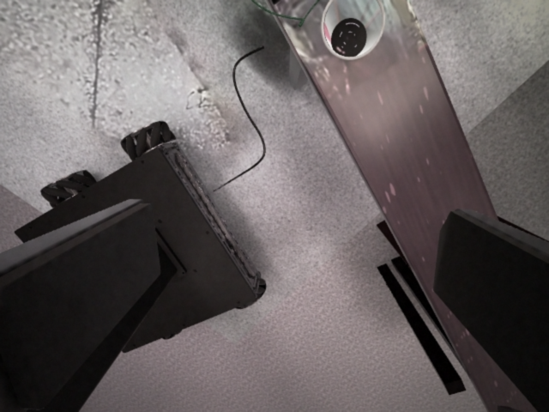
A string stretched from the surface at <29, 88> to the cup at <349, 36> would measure 112.4 cm.
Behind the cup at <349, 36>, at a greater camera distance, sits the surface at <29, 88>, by 55.9 cm.
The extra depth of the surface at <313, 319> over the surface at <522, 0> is 42.6 cm.
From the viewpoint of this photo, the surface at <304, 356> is 126.7 cm away.
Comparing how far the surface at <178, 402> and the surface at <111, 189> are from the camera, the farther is the surface at <178, 402>.
